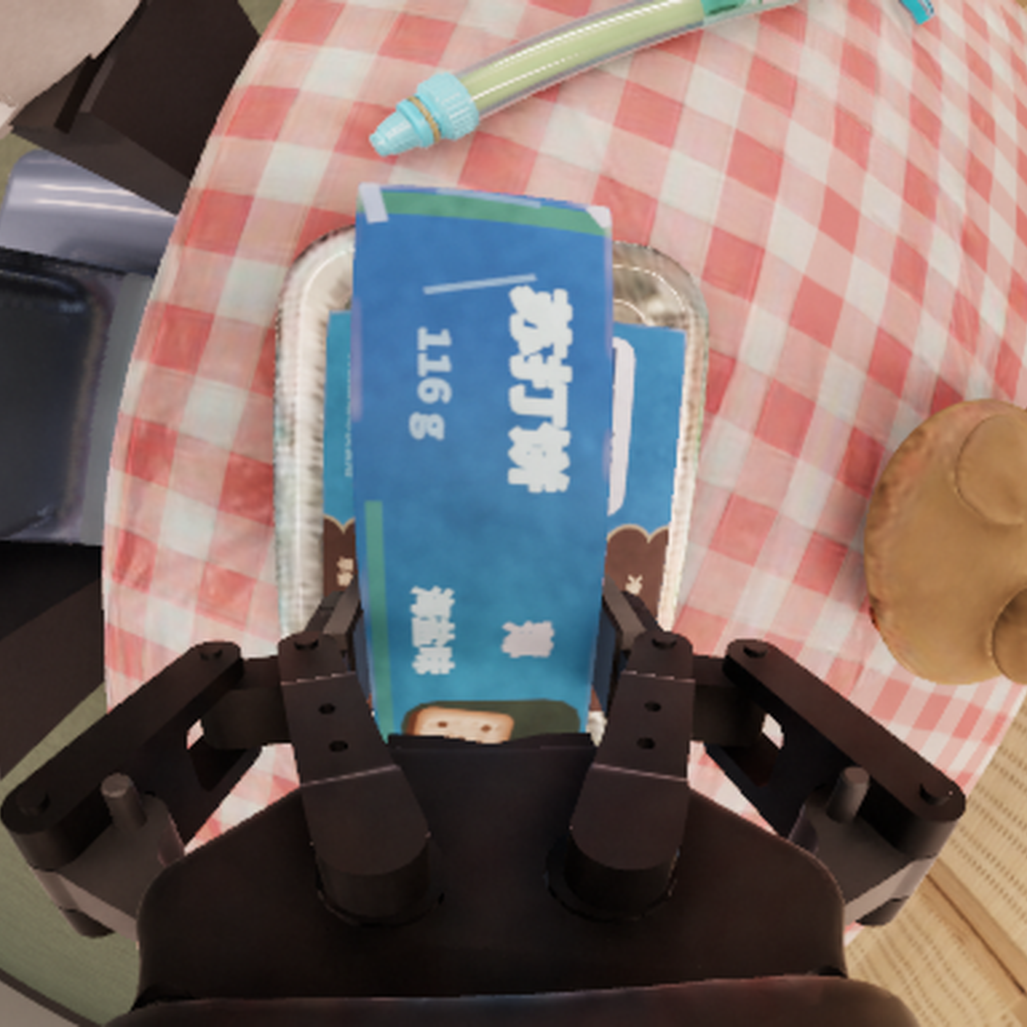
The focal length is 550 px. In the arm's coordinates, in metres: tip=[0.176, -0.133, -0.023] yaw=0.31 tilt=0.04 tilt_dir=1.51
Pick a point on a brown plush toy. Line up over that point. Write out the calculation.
Brown plush toy: pixel (1020, 546)
Spot straight below the gripper: (479, 587)
Gap right in the image ≈ 0.231 m
Gap up in the image ≈ 0.010 m
Image right, in the arm's axes = (cos(yaw), sin(yaw)) = (cos(0.31), sin(0.31)) = (0.952, 0.305)
Image up, in the arm's axes = (-sin(yaw), cos(yaw)) = (-0.305, 0.952)
Move = gap right · image right + gap up · image up = 0.231 · (0.952, 0.305) + 0.010 · (-0.305, 0.952) = (0.217, 0.080) m
Goal = tip + move = (0.176, -0.133) + (0.217, 0.080) = (0.393, -0.053) m
Length of the move = √(0.217² + 0.080²) = 0.231 m
Already lined up (within 0.02 m)? 0.231 ≥ 0.02, so no
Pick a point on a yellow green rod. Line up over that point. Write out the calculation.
Yellow green rod: pixel (592, 44)
Spot straight below the gripper: (479, 587)
Gap right in the image ≈ 0.054 m
Gap up in the image ≈ 0.223 m
Image right, in the arm's axes = (cos(yaw), sin(yaw)) = (cos(0.31), sin(0.31)) = (0.952, 0.305)
Image up, in the arm's axes = (-sin(yaw), cos(yaw)) = (-0.305, 0.952)
Move = gap right · image right + gap up · image up = 0.054 · (0.952, 0.305) + 0.223 · (-0.305, 0.952) = (-0.017, 0.229) m
Goal = tip + move = (0.176, -0.133) + (-0.017, 0.229) = (0.159, 0.096) m
Length of the move = √((-0.017)² + 0.229²) = 0.230 m
Already lined up (within 0.02 m)? 0.230 ≥ 0.02, so no
